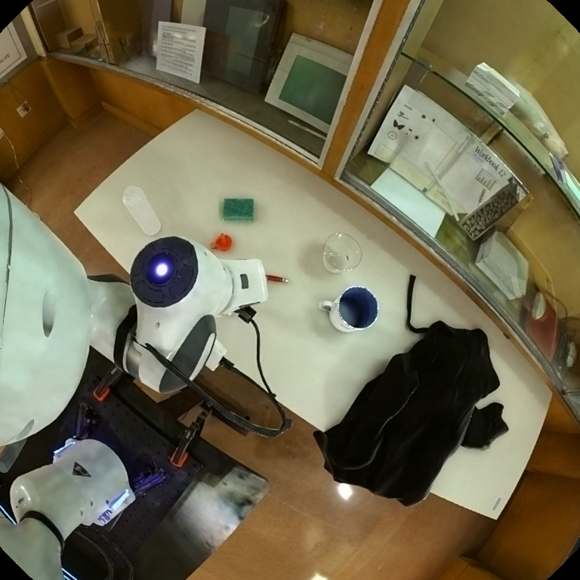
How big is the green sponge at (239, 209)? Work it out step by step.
Real span ~ 8.0 cm
Endpoints: (223, 209), (253, 210)
Apparent span = sqrt((253 - 223)**2 + (210 - 209)**2) = 30 px
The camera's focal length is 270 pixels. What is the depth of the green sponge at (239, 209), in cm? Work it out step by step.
Depth = focal length * real span / apparent span = 270 * 8.0 / 30 = 72.0 cm
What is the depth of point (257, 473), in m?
0.467
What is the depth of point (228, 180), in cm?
71.6
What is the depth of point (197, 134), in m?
0.755
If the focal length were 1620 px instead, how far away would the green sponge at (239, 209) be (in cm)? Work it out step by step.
Depth = focal length * real span / apparent span = 1620 * 8.0 / 30 = 432.0 cm
